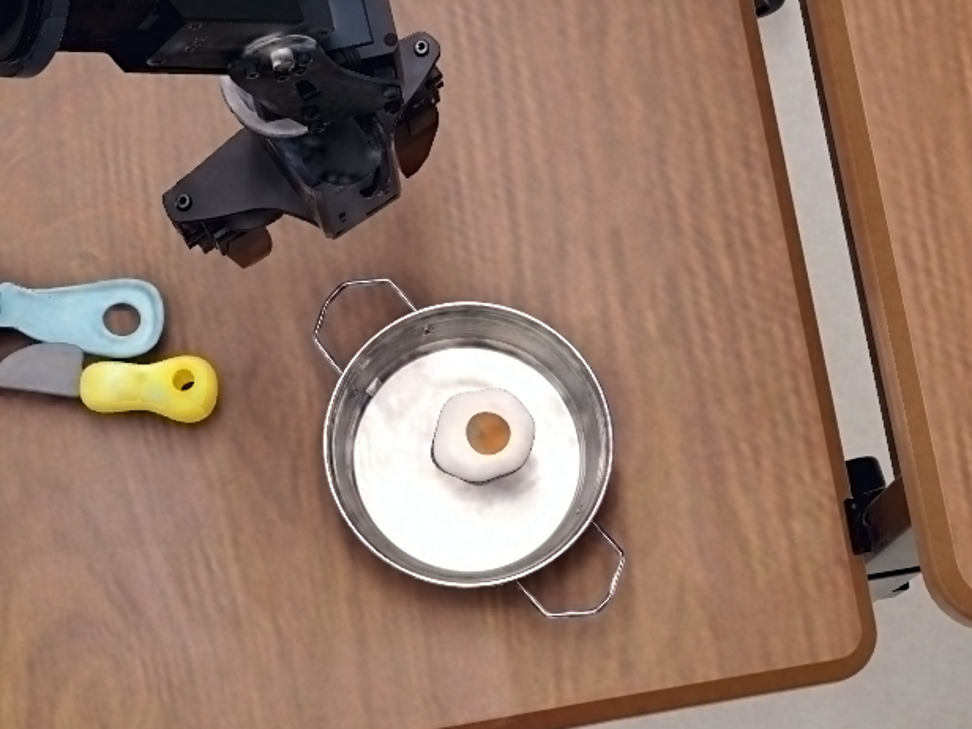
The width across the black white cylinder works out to 3.4 cm.
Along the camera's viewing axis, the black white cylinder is 86.5 cm out.
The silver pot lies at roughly 89.8 cm from the camera.
